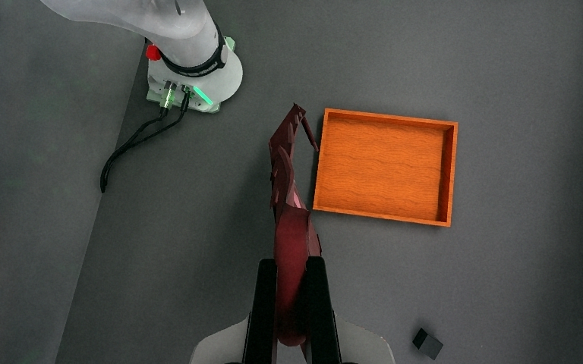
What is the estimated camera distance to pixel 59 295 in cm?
65.8

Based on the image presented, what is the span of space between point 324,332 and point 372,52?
74.8cm

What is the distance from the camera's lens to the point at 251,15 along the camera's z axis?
734 millimetres

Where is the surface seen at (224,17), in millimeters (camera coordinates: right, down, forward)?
(-166, -407, 737)

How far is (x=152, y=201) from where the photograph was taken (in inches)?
27.34

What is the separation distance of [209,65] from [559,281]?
849 millimetres

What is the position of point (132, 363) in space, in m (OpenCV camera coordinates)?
(-0.351, 0.401, 0.656)

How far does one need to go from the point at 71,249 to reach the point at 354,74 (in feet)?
2.493

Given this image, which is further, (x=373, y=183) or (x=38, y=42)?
(x=373, y=183)

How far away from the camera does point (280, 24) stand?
72.7 centimetres

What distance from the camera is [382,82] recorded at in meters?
0.699

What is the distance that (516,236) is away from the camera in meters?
0.646

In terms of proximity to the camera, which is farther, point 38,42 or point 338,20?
point 338,20

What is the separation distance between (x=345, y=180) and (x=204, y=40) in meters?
0.397

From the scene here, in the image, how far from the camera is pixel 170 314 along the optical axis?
2.179 feet

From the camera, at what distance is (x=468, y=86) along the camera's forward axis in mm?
688

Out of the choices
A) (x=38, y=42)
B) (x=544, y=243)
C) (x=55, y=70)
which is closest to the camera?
(x=38, y=42)
